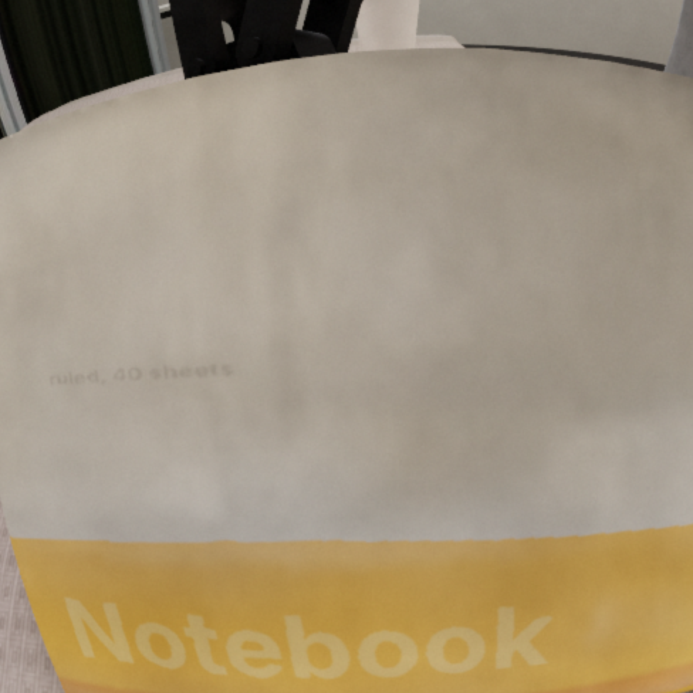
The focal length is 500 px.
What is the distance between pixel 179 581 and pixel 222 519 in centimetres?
1.9

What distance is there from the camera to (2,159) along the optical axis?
97 mm

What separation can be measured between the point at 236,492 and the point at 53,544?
0.174 feet

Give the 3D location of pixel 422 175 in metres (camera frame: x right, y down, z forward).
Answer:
(0.013, -0.031, 0.086)

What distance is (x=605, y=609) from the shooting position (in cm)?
8.7

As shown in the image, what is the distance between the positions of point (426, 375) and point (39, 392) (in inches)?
3.34

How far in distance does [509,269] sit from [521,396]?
2.3 centimetres

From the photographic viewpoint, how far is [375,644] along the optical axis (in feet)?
0.304

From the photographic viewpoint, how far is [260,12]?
3.56 inches

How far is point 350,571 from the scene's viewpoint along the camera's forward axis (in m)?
0.093

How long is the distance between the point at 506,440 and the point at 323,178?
5.9 cm

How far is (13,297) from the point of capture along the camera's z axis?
0.098 metres

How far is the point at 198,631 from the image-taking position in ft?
0.318

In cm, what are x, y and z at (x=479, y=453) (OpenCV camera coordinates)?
(2.4, 2.0, 8.9)

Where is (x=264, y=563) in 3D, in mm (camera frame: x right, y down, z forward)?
(-18, 43, 95)

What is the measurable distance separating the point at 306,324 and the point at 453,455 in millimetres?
36

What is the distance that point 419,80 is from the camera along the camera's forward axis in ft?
0.276

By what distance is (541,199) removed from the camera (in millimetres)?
84
